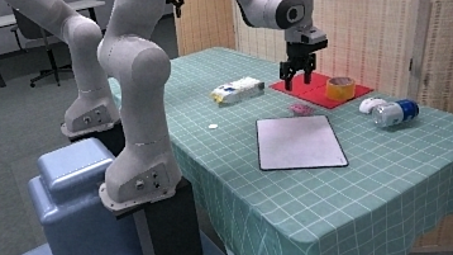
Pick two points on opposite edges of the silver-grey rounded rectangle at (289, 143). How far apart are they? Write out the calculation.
Physical span ≈ 22.4 cm
Edge pixels: (258, 145), (337, 140)
Span in the image = √((337 − 258)² + (145 − 140)²) = 79 px
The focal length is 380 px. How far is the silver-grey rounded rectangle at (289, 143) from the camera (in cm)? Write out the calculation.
Distance = focal length × physical span ÷ span in the image = 380 × 22.4 ÷ 79 = 107.7 cm
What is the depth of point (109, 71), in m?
0.866
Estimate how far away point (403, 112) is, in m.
1.080
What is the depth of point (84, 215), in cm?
106.8
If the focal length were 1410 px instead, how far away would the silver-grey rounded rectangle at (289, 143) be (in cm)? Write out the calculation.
Distance = focal length × physical span ÷ span in the image = 1410 × 22.4 ÷ 79 = 399.8 cm
